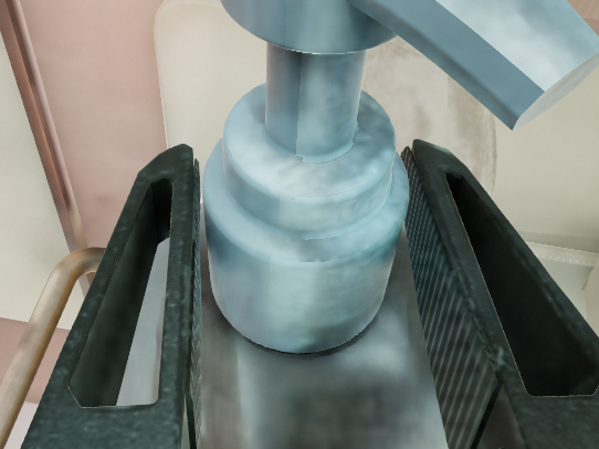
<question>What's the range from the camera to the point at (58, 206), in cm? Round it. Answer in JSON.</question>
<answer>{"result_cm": 45}</answer>
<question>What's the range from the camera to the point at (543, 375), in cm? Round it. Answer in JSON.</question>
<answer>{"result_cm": 9}</answer>
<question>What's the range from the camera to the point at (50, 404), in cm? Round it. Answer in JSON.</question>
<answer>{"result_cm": 7}</answer>
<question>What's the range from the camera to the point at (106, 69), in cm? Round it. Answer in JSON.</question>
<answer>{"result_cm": 37}</answer>
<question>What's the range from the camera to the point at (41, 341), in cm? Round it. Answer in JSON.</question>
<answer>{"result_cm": 39}</answer>
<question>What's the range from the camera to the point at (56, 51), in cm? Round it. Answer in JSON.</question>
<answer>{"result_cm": 37}</answer>
